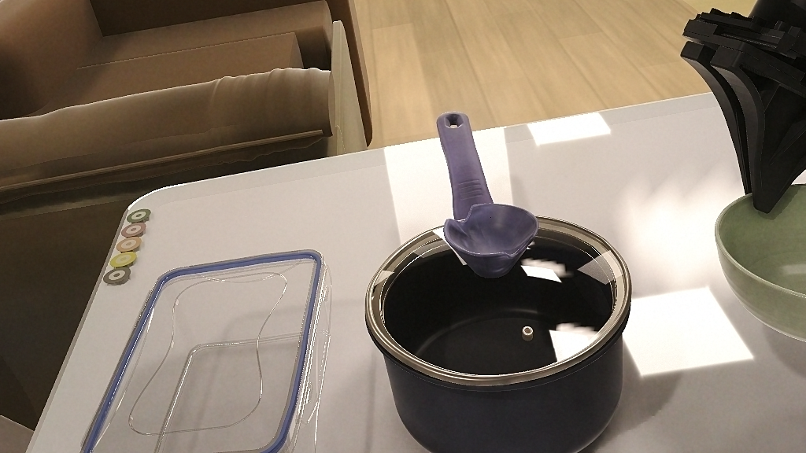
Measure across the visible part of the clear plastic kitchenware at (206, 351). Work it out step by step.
Actual size ≈ 13.7 cm
Edges: (121, 351), (327, 351)
Size in the image = 327 - 121 = 206 px
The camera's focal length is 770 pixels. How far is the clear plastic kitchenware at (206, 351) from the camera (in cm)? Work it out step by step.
Depth = focal length × actual size / size in the image = 770 × 13.7 / 206 = 51.2 cm
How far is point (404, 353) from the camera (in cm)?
45.1
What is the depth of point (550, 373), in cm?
42.6
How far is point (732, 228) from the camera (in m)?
0.505
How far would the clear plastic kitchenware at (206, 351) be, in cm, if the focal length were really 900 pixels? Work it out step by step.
Depth = focal length × actual size / size in the image = 900 × 13.7 / 206 = 59.9 cm
